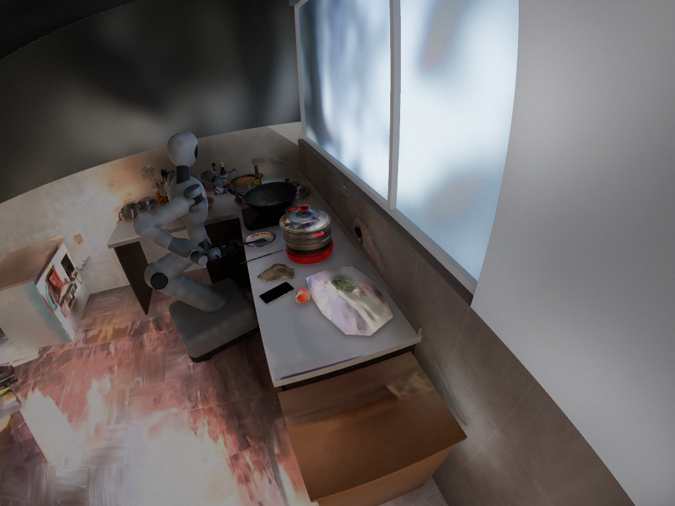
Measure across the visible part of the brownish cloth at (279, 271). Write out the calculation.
True size ≈ 17.7 cm
Edge pixels: (258, 275), (293, 269)
Size in pixels = √((293 − 258)² + (275 − 269)²) = 36 px
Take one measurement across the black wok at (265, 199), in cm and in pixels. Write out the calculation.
True size ≈ 36.2 cm
Edge pixels: (236, 199), (294, 199)
Size in pixels = 294 − 236 = 58 px
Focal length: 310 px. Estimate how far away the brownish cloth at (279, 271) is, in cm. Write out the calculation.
Distance = focal length × true size / size in pixels = 310 × 17.7 / 36 = 152.4 cm
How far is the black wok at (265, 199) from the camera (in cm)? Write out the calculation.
Distance = focal length × true size / size in pixels = 310 × 36.2 / 58 = 193.5 cm
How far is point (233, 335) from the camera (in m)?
2.026
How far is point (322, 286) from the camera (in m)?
1.396
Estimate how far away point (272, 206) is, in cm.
181.7
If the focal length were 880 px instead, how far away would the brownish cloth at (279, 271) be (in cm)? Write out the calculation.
Distance = focal length × true size / size in pixels = 880 × 17.7 / 36 = 432.7 cm
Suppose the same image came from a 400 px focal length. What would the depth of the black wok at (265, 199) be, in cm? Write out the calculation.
Distance = focal length × true size / size in pixels = 400 × 36.2 / 58 = 249.7 cm
